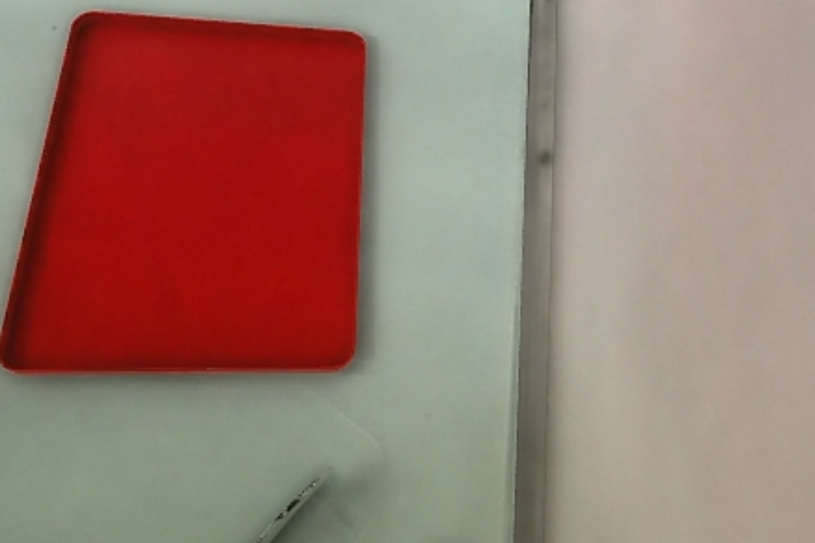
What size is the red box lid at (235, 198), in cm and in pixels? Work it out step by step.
Real size ≈ 20.4 cm
Edges: (33, 192), (359, 203)
Size in the image = √((359 - 33)² + (203 - 192)²) = 326 px
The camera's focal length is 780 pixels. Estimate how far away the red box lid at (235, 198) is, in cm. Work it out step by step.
Depth = focal length · real size / size in the image = 780 · 20.4 / 326 = 48.8 cm
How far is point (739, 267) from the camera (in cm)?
28.2
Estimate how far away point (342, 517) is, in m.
0.455
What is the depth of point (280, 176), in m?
0.537
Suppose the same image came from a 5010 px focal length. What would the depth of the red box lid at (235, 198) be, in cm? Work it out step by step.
Depth = focal length · real size / size in the image = 5010 · 20.4 / 326 = 313.5 cm
